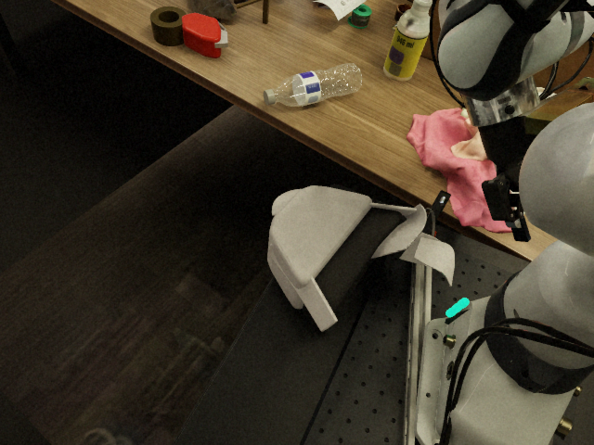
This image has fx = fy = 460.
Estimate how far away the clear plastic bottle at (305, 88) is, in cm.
97.1
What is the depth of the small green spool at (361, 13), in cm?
106.7
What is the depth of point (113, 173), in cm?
167.8
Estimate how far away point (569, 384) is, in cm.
46.8
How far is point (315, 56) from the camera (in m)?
1.066
